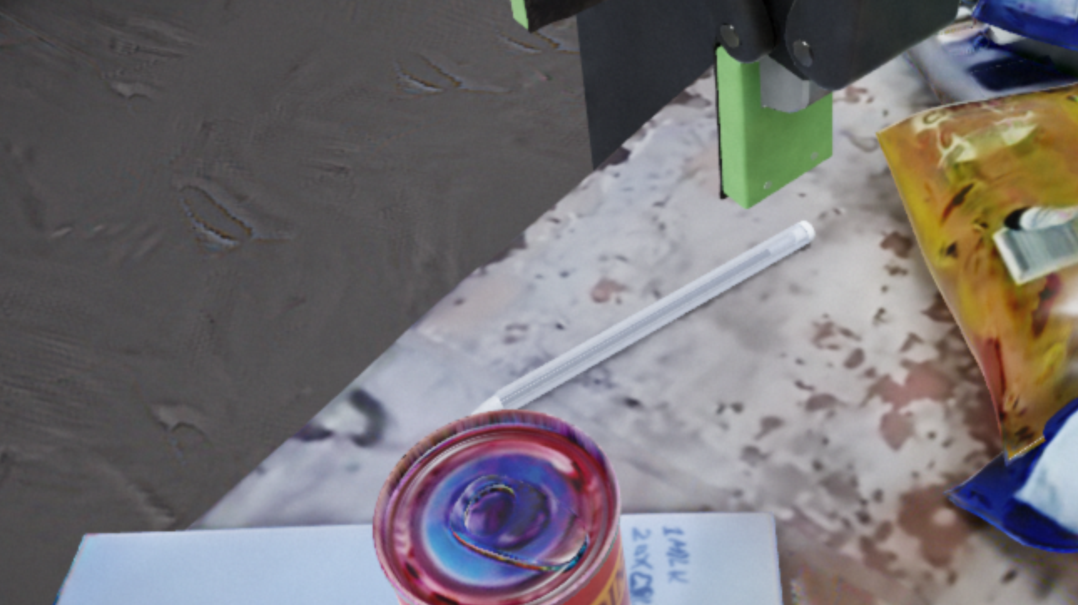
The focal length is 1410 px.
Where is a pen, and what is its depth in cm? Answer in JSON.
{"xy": [786, 246], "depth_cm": 48.4}
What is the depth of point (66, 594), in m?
0.392
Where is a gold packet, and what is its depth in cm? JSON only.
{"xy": [993, 189], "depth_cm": 45.5}
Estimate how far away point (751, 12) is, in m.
0.230
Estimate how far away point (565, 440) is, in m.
0.327
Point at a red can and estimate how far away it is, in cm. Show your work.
Position in the image: (470, 545)
Opposite edges: (396, 593), (624, 562)
Size in pixels = sqrt((624 - 396)^2 + (593 - 562)^2) = 230 px
Real size: about 5.1 cm
Distance = focal length * real size / size in pixels = 1410 * 5.1 / 230 = 31.3 cm
